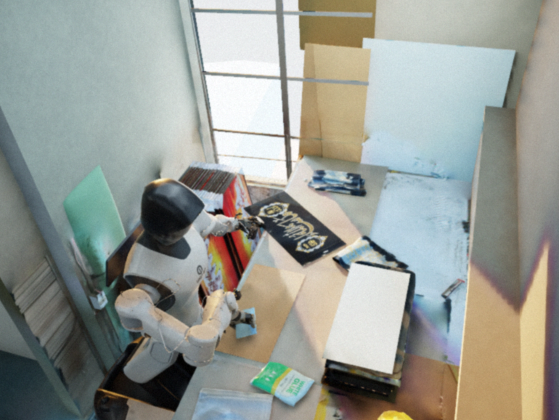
Q1. Quick one: how much further out is the flat ornamental rectangle seen at (x=284, y=224) than the flat board seen at (x=369, y=345)? (in m)
A1. 0.85m

Q2. Can you tell how far the spot at pixel (x=305, y=381) is from the camera? (in m)
A2. 1.97m

Q3. Estimate, in the real 3D scene, the distance from the spot at pixel (x=557, y=327) to the flat ornamental rectangle seen at (x=284, y=224). (in m)
A3. 1.79m

